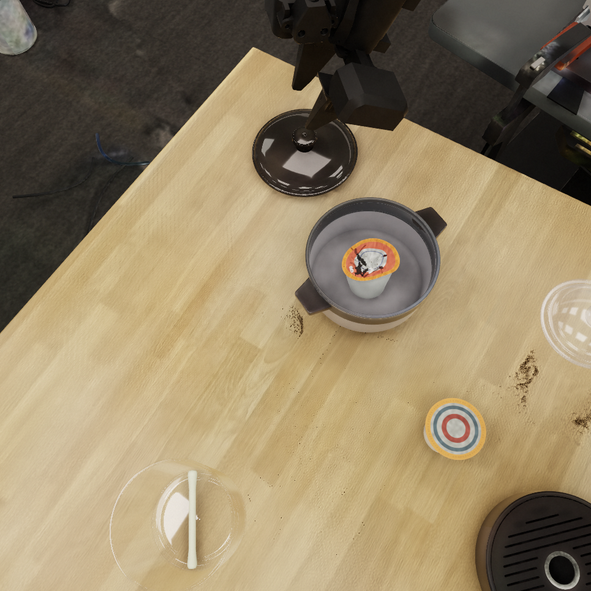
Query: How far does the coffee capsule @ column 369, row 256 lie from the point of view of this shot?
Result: 47.2 cm
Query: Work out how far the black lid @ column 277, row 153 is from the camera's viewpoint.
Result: 56.0 cm
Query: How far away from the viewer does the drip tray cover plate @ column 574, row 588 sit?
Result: 38.2 cm
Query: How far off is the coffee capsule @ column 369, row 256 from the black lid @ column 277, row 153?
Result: 17.6 cm
